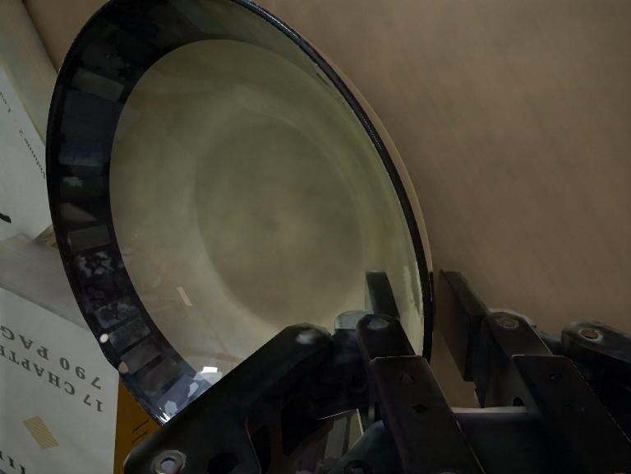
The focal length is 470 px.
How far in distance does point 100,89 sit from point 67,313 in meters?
0.148

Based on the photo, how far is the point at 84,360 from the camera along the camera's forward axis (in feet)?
0.960

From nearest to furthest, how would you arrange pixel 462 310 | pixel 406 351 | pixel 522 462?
1. pixel 522 462
2. pixel 406 351
3. pixel 462 310

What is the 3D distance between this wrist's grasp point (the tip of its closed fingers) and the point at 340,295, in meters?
0.048

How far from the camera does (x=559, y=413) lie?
0.275 feet

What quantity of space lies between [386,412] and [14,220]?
0.343 meters

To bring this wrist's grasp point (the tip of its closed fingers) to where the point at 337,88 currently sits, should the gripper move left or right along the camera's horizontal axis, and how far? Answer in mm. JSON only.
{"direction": "left", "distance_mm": 29}

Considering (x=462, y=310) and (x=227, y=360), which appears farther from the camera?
(x=227, y=360)

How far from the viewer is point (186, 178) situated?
0.243 m

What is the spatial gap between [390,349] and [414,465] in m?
0.040

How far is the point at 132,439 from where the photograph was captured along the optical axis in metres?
0.335

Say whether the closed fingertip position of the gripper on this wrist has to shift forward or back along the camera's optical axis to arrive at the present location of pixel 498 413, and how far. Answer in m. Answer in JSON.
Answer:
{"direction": "back", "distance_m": 0.076}

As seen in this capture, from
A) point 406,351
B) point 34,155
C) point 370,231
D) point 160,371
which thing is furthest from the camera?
point 34,155

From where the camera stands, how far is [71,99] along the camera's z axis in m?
0.208

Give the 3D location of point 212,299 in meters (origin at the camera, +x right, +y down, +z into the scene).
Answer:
(-0.056, 0.034, 0.257)

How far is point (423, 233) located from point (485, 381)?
0.142 ft

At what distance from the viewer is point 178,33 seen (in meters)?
0.179

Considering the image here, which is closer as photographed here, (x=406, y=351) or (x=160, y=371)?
(x=406, y=351)

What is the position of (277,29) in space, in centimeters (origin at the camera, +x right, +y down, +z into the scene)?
(-1.1, -5.9, 13.3)

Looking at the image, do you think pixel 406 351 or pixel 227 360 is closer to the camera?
pixel 406 351

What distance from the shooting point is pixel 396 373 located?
9.6cm

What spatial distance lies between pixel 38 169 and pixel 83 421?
0.562 feet

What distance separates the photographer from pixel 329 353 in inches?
4.60

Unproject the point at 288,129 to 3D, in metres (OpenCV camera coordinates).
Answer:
(-0.011, -0.046, 0.200)

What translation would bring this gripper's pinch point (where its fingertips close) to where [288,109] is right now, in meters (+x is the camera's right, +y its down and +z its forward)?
(-0.046, -0.073, 0.022)

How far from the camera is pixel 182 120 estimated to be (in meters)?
0.224

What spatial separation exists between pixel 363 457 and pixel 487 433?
2.5cm
